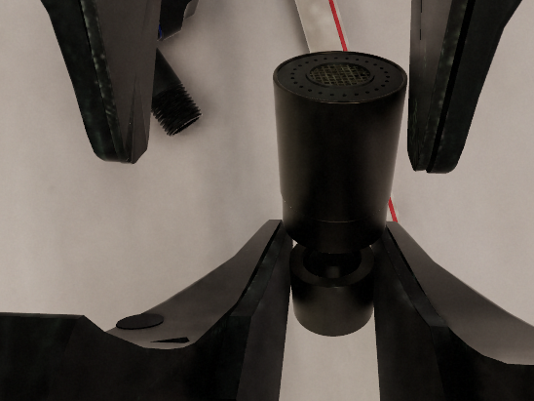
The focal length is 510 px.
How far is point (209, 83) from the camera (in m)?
0.264
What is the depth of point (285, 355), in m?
0.258
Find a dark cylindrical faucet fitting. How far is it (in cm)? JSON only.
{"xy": [323, 118], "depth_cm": 10.1}
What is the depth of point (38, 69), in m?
0.237
